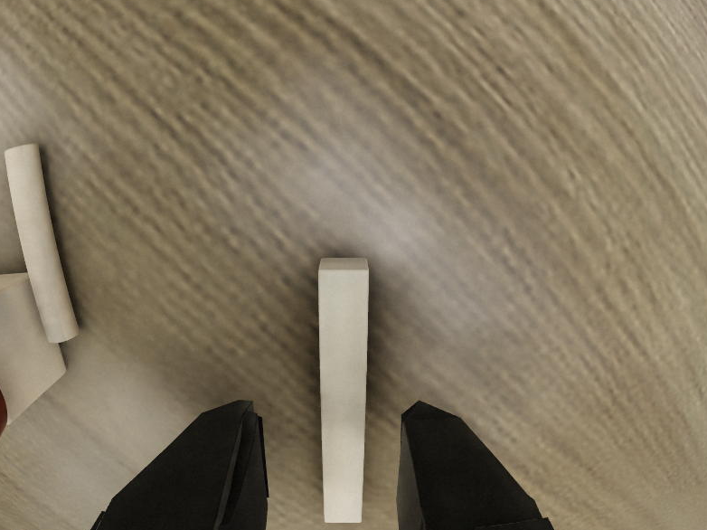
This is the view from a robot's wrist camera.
- What's the camera's distance to the point at (403,20) (inches)?
- ~3.2 in
- How far does the small wooden rod at (47,302) lie from the point of view of this shot (inches)?
- ~3.4 in
- Tell me the distance from the viewpoint to the point at (683,159). (in inches)
- ~3.5 in
- Which object, the point at (392,512) or the point at (345,151), has more distance to the camera?
- The point at (392,512)
- Give me the range from the camera to the point at (574,168). (in inches)
- ~3.5 in
- Straight-line distance, the small wooden rod at (47,302) to the point at (574,168) (inches)?
- ~5.0 in
